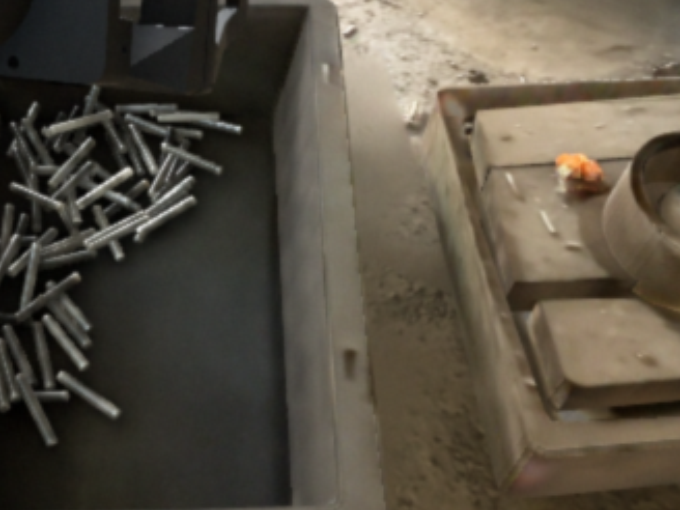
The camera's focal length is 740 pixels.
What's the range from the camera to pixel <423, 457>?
52 cm from the camera.

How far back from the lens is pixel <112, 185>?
58 cm.

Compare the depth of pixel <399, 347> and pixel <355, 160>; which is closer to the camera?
Going with pixel <399, 347>.

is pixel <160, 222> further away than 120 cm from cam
No

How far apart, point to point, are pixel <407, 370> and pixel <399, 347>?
~2 cm

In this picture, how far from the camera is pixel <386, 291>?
58 cm.

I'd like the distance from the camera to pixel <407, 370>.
It's roughly 55 cm from the lens.

